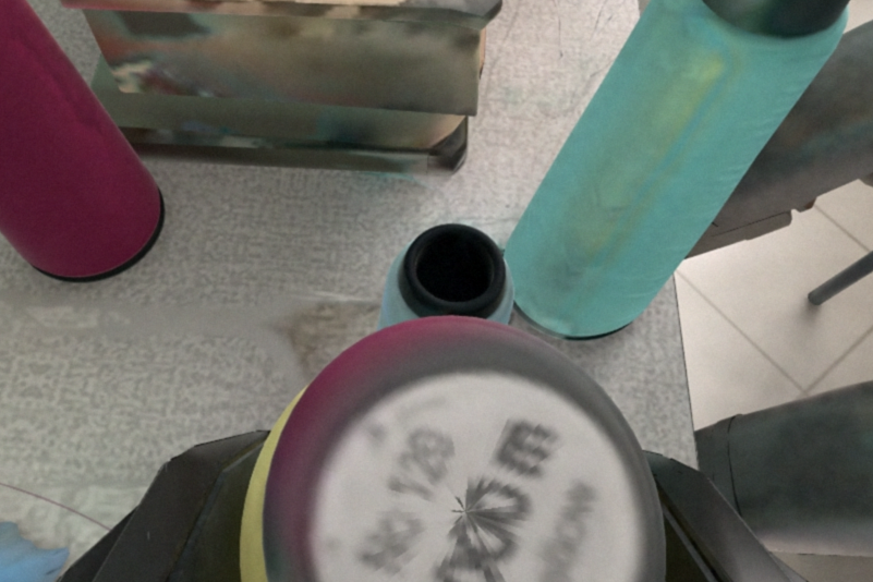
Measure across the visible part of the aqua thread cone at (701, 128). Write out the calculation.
True size ≈ 4.9 cm
Edges: (608, 72), (753, 159)
Size in pixels = √((753 − 608)² + (159 − 72)²) = 169 px
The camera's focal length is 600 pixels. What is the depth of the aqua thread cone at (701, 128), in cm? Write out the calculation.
Depth = focal length × true size / size in pixels = 600 × 4.9 / 169 = 17.4 cm
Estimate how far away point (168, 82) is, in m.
0.259
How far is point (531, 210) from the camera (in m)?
0.243
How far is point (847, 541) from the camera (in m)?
0.327
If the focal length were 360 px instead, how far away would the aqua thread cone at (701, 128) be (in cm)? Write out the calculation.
Depth = focal length × true size / size in pixels = 360 × 4.9 / 169 = 10.4 cm
